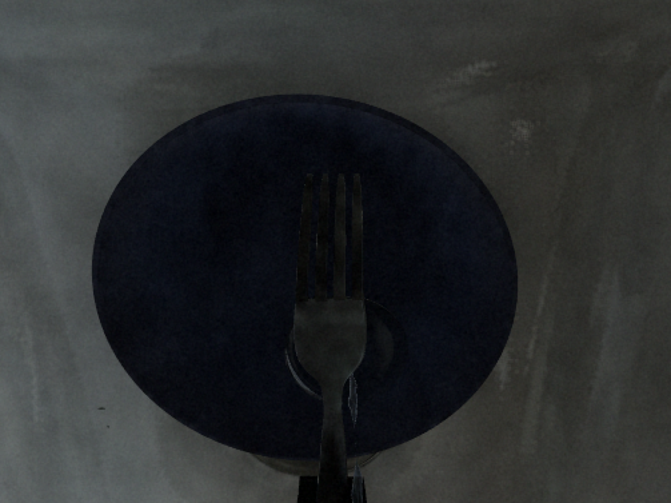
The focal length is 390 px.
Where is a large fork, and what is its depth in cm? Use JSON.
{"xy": [328, 324], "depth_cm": 14.5}
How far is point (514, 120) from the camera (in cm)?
19.9
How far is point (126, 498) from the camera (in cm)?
27.5
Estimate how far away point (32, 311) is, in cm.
22.6
